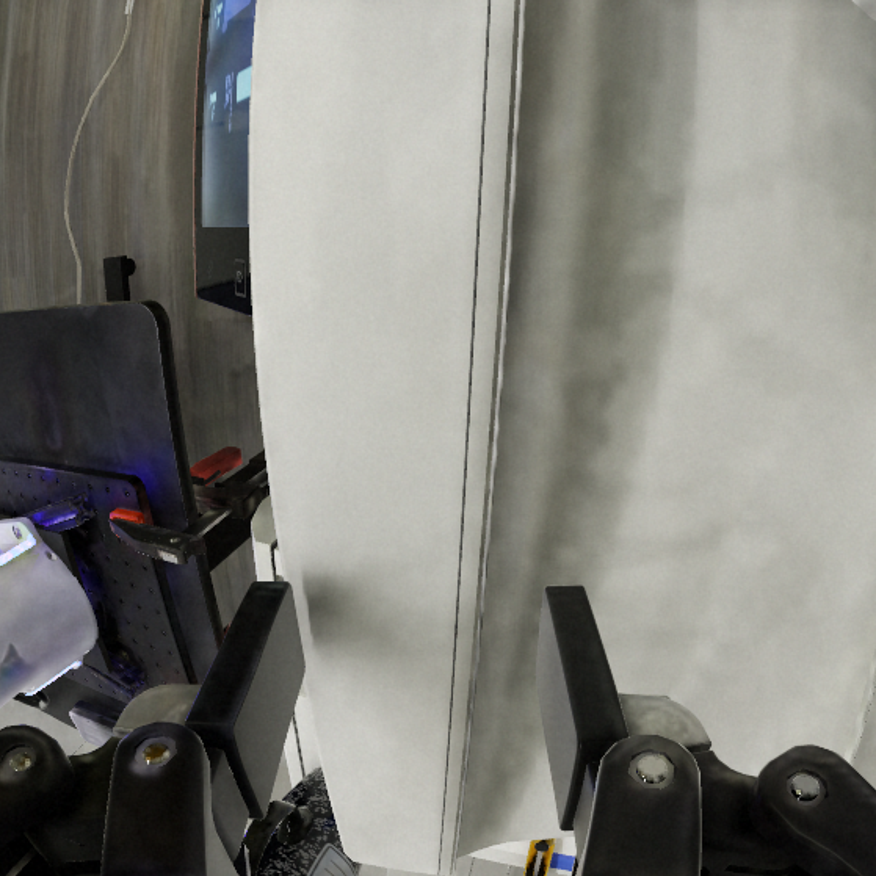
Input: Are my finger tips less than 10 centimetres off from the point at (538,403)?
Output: yes
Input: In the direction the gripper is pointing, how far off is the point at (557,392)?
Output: 1.1 inches forward.
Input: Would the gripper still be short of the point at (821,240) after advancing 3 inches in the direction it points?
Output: no
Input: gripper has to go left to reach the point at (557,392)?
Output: no
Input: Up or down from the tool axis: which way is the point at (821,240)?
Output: It's up in the gripper's frame.
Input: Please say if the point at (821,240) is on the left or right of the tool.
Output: Right, I think.
